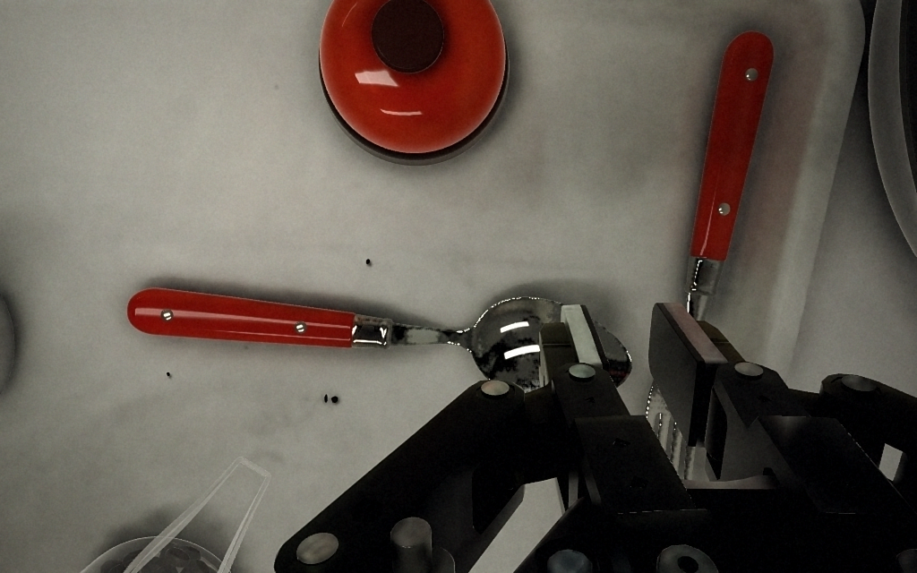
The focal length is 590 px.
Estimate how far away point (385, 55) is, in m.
0.186
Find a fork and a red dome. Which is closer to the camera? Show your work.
Fork: at (748, 47), depth ≈ 22.0 cm
Red dome: at (386, 52), depth ≈ 18.6 cm
Depths: 18.6 < 22.0
Closer to the camera: red dome
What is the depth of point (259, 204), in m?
0.232
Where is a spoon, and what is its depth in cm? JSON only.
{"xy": [498, 346], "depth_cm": 24.0}
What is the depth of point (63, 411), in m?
0.239
